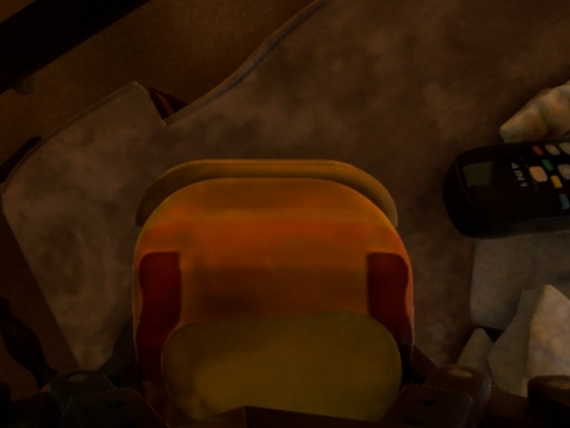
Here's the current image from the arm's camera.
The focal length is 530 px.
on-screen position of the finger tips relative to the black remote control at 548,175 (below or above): below
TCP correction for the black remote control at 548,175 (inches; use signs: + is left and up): [-5.0, 2.4]
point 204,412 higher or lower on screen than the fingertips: lower
